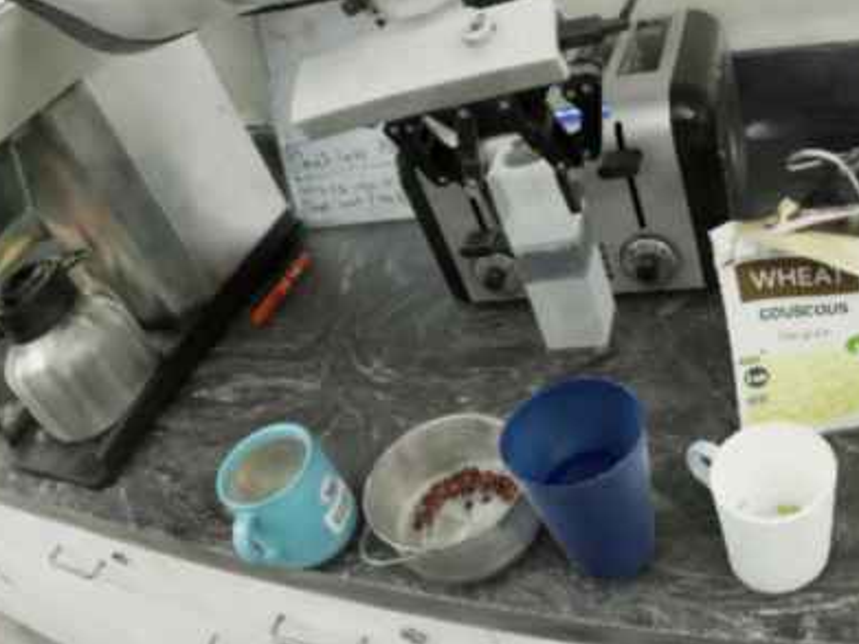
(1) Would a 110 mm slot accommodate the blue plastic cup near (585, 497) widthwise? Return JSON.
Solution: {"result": true}
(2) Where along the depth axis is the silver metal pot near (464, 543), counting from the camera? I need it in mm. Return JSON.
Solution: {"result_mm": 494}
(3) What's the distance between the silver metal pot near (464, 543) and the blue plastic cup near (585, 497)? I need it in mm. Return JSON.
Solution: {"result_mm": 109}
